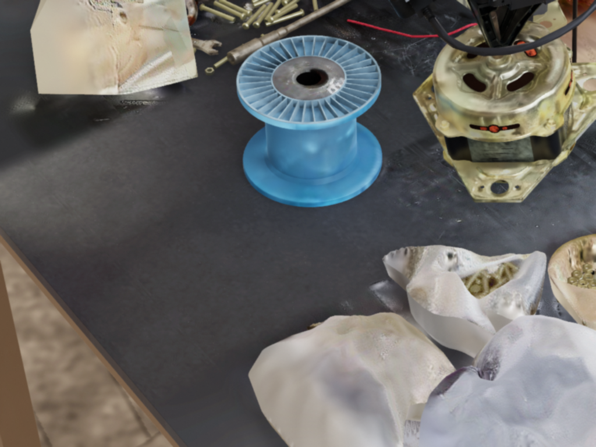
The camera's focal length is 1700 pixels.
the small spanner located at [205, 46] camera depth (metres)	1.65
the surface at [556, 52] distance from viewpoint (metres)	1.44
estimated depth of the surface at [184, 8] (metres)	1.63
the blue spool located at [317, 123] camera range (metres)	1.41
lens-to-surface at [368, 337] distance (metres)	1.28
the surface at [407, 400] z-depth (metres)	1.26
